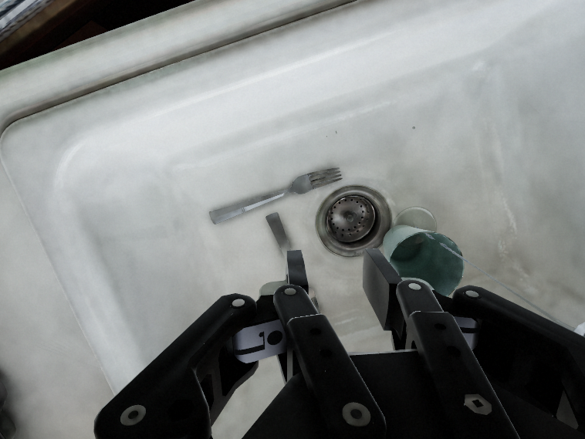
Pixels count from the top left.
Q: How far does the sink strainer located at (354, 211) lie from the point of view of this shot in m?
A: roughly 0.566 metres
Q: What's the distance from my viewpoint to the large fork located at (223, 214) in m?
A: roughly 0.515 metres
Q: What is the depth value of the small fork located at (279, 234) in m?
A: roughly 0.523 metres
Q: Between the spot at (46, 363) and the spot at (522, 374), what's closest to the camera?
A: the spot at (522, 374)
